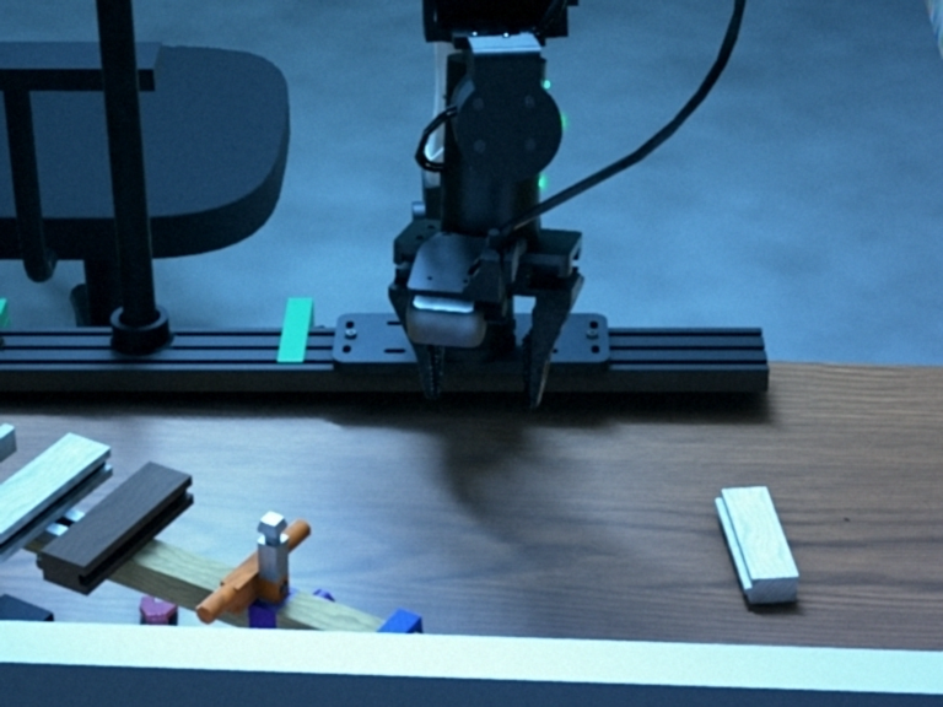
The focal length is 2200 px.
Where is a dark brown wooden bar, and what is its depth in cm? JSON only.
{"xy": [91, 555], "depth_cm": 118.9}
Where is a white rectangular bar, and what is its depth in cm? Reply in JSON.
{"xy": [742, 527], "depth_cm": 144.8}
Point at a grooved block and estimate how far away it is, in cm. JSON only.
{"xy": [69, 479], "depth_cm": 125.1}
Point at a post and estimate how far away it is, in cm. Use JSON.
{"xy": [279, 548], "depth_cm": 116.6}
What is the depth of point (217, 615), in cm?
115.6
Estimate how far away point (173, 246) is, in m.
2.451
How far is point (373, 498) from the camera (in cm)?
151.1
